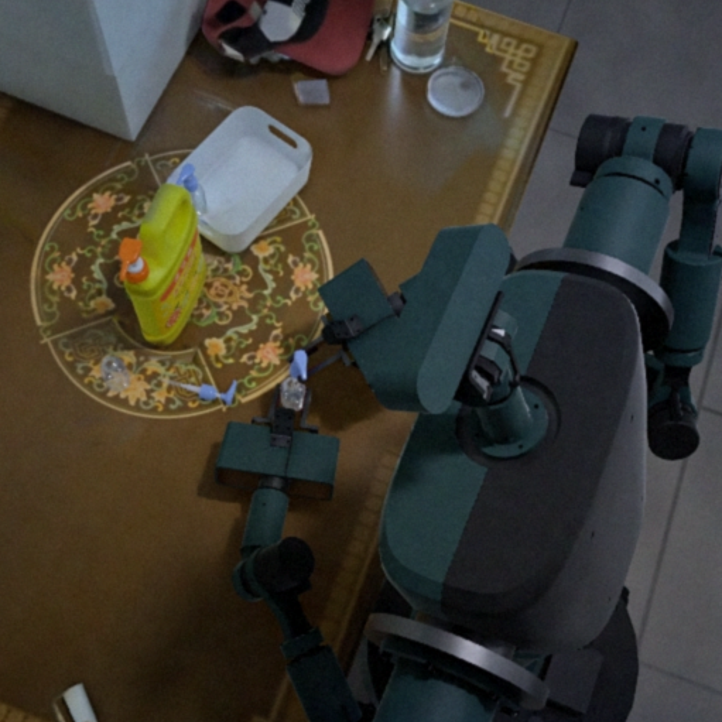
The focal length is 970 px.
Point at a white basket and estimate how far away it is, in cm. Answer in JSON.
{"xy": [269, 168], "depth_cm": 151.6}
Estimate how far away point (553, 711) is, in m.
1.711
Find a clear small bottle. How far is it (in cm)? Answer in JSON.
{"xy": [113, 373], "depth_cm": 131.8}
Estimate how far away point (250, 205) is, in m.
1.490
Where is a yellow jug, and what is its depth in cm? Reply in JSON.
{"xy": [160, 317], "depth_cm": 130.7}
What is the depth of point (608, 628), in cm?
177.1
